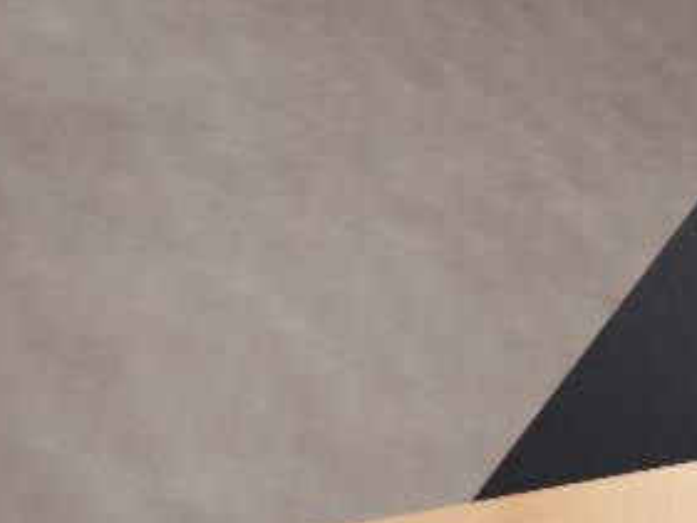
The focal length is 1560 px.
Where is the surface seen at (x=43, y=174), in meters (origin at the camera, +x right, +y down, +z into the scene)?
(-0.302, -0.086, 1.538)

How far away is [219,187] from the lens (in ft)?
5.362

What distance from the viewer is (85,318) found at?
1421mm

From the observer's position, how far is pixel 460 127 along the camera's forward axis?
189.9cm

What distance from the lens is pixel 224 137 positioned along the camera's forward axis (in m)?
1.698

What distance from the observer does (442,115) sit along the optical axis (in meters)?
1.904

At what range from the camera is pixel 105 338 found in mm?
1413

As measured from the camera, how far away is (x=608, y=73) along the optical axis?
2142 mm

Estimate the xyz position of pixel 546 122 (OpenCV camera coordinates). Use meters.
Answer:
(0.249, -0.174, 1.988)

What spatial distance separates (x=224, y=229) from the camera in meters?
1.589

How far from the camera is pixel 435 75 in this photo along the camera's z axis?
1961mm
